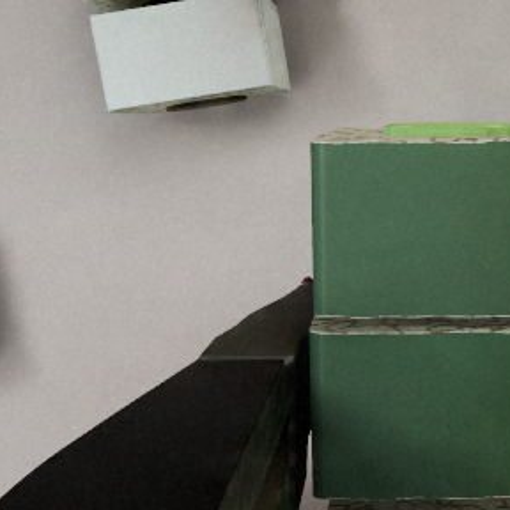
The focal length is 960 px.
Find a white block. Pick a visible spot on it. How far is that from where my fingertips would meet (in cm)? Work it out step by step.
Where the fingertips would meet: at (440, 298), depth: about 15.0 cm
White block: at (147, 68), depth: about 20.4 cm
Ahead = object depth - fingertip depth = 20.4 - 15.0 = 5.4 cm
Right of the fingertips: about -6.0 cm
Down from the fingertips: about -4.7 cm
Total distance = sqrt(ahead^2 + right^2 + down^2) = sqrt(5.4^2 + (-6.0)^2 + (-4.7)^2) = 9.3 cm
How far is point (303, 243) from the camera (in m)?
0.246
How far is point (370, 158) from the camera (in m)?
0.111
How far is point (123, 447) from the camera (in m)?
0.097
